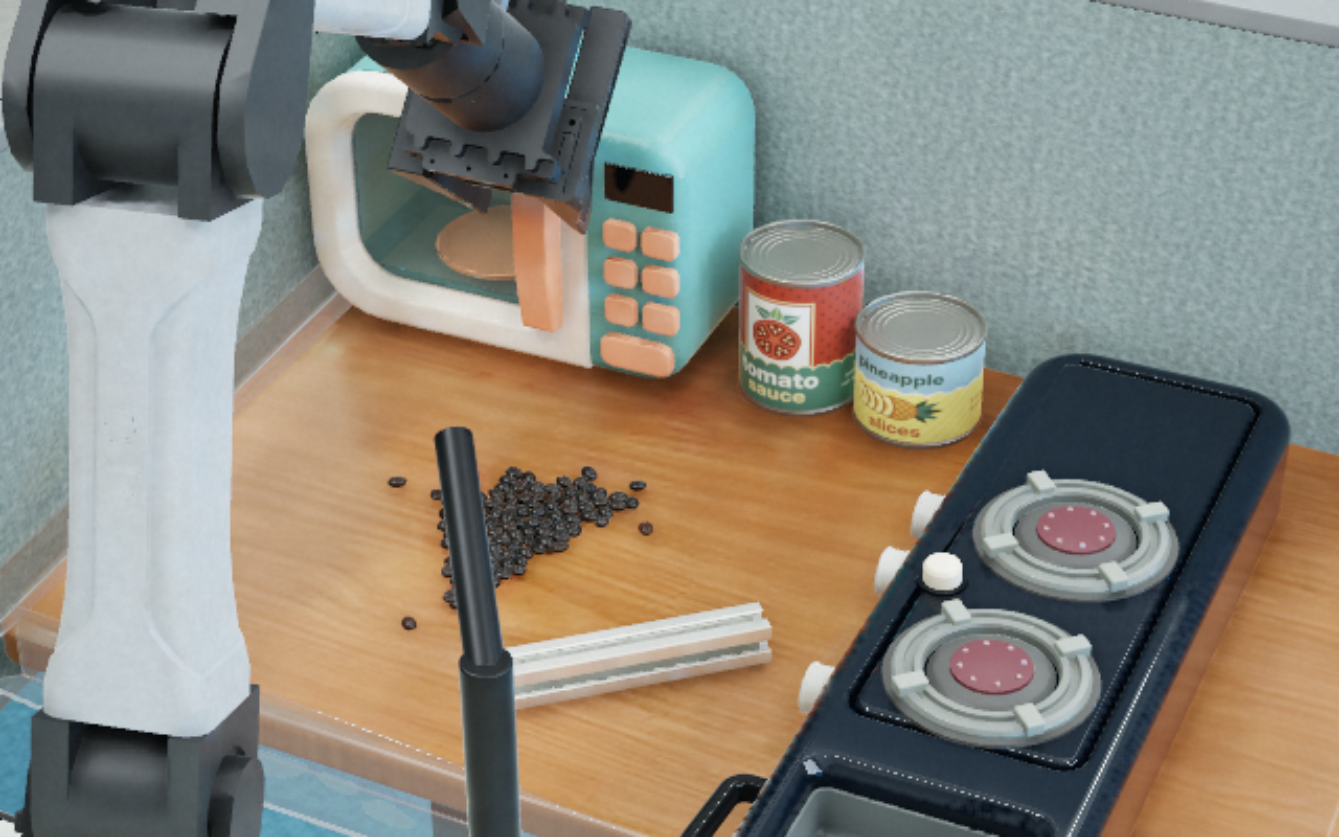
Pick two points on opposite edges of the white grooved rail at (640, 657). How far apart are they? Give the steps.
Actual span ~ 2.7 cm
Opposite edges: (635, 626), (646, 684)
Apparent span = sqrt((646 - 635)**2 + (684 - 626)**2) = 59 px
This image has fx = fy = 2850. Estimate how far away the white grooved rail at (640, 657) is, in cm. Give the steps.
Distance = focal length * actual span / apparent span = 2850 * 2.7 / 59 = 130.4 cm
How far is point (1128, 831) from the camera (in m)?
1.226
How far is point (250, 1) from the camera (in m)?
0.979
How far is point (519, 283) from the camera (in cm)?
151.3
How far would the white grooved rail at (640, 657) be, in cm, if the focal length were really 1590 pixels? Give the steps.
Distance = focal length * actual span / apparent span = 1590 * 2.7 / 59 = 72.8 cm
